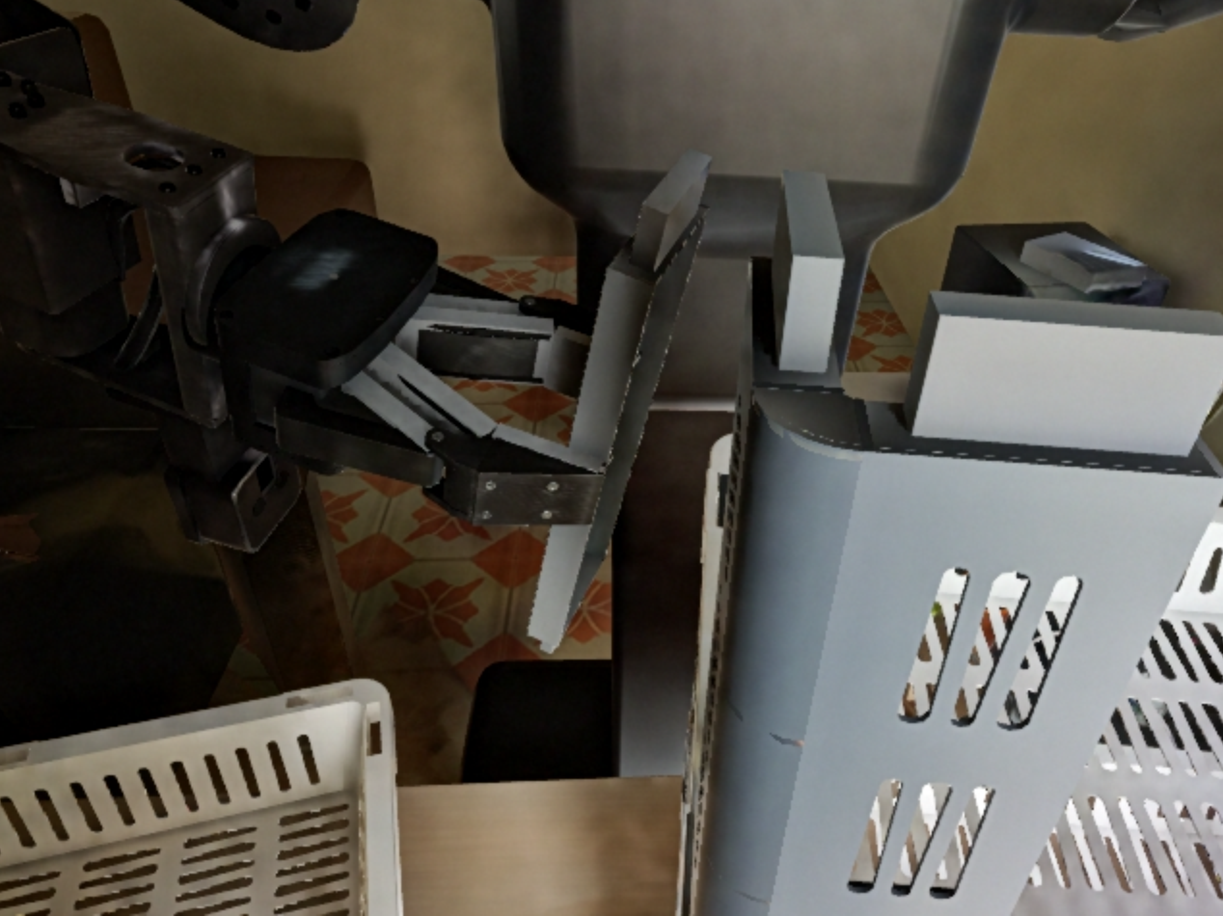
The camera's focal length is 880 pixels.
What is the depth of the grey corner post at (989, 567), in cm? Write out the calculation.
Actual size ≈ 7.0 cm
Endpoints: (721, 540), (1177, 586)
Apparent size = √((1177 − 721)² + (586 − 540)²) = 458 px
Distance from the camera = focal length × actual size ÷ apparent size = 880 × 7.0 ÷ 458 = 13.4 cm
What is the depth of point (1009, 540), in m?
0.129
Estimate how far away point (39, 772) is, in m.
0.528
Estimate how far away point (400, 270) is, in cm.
30.9
